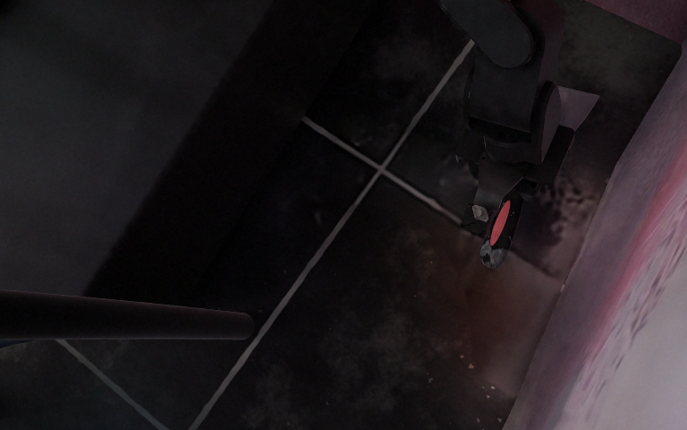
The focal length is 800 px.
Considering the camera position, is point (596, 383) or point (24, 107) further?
point (24, 107)

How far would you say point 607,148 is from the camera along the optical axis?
91.0 centimetres

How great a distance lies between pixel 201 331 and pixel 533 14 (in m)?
0.43

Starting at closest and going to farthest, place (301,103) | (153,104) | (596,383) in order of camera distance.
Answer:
(596,383), (153,104), (301,103)

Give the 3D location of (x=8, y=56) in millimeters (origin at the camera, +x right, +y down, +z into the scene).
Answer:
(-342, -161, 813)

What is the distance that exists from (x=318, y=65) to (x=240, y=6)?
16.9 cm

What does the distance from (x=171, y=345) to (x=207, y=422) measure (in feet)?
0.34

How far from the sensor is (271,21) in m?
0.78

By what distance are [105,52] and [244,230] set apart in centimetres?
28.3

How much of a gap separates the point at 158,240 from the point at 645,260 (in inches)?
21.12

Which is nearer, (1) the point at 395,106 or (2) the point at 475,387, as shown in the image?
(2) the point at 475,387

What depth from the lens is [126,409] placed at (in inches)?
37.49

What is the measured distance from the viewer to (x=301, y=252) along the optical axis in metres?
0.95

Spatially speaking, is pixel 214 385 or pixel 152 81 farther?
pixel 214 385

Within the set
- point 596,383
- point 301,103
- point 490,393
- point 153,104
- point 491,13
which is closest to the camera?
point 596,383

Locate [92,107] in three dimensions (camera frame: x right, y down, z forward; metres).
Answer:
(-0.245, -0.105, 0.779)

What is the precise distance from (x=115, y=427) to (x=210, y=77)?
0.45m

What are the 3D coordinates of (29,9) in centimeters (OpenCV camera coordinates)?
(-32.5, -21.2, 82.2)

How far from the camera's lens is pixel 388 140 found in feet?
3.17

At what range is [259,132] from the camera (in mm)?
879

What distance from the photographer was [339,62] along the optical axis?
1004 mm

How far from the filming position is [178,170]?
2.525ft

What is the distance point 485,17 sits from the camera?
652 millimetres
